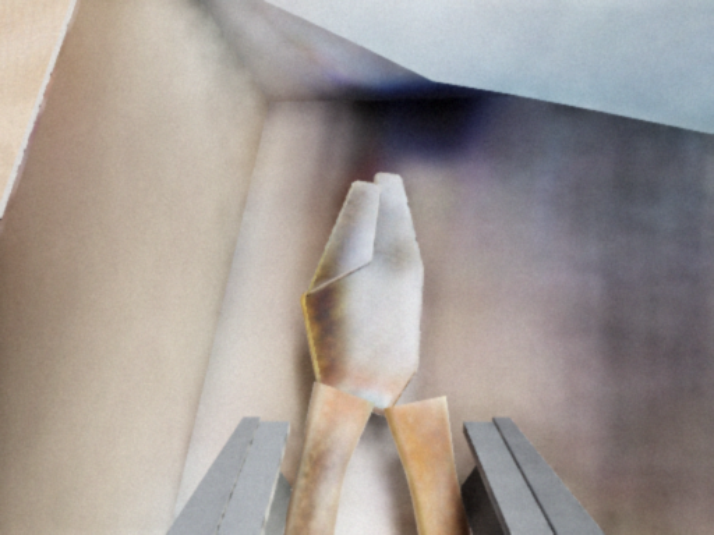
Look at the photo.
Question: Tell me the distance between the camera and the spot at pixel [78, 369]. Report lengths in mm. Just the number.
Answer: 131

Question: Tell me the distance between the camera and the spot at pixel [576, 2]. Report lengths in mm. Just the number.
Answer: 132

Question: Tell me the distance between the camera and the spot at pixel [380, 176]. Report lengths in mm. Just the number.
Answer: 166

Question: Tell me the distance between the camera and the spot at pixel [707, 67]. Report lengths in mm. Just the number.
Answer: 136

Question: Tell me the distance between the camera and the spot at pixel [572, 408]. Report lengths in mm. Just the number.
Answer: 158

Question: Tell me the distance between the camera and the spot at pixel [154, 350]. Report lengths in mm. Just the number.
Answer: 158

